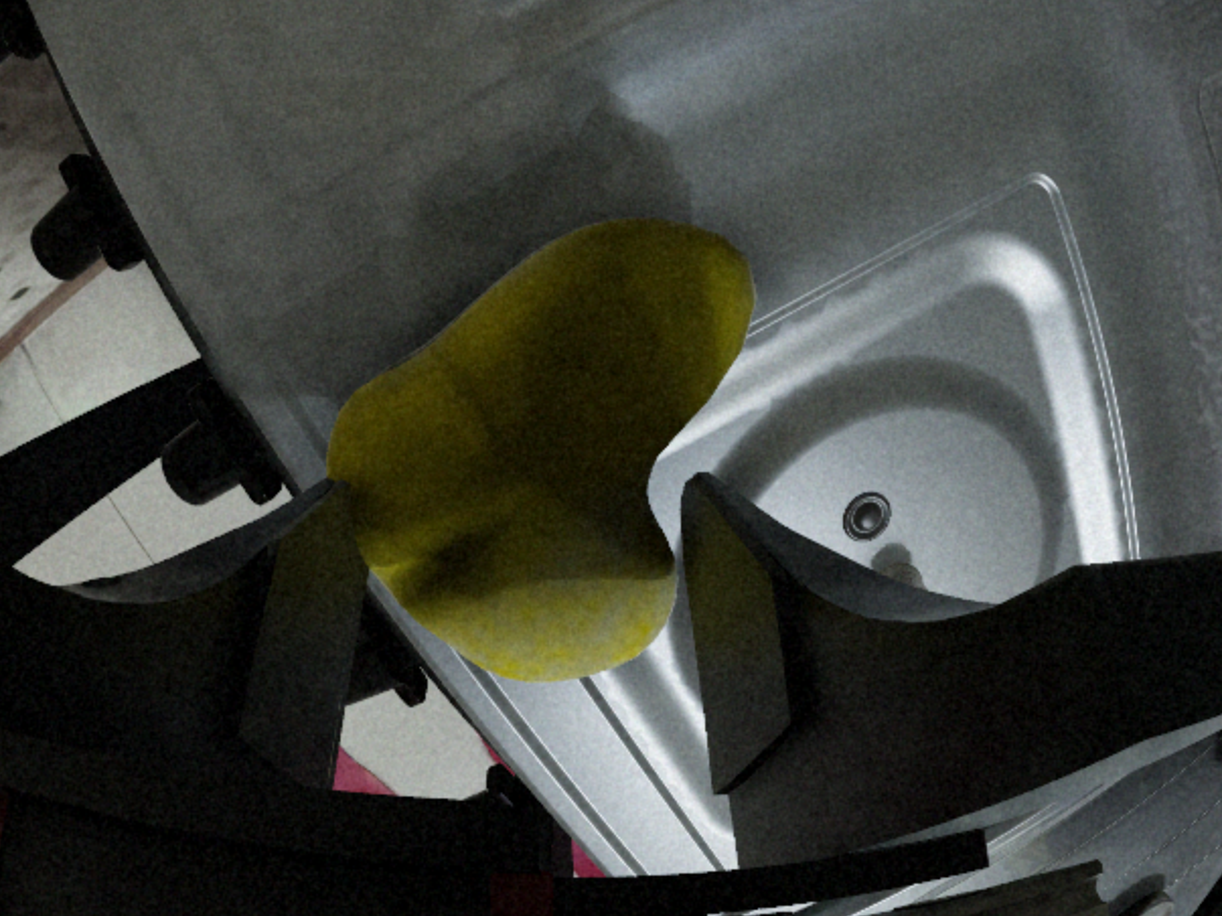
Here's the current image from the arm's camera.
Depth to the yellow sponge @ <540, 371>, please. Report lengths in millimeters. It's roughly 132 millimeters from the lens.
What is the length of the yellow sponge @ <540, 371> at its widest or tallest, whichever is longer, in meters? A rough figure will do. Probably 0.09 meters.
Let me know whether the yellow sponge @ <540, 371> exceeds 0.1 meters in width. No
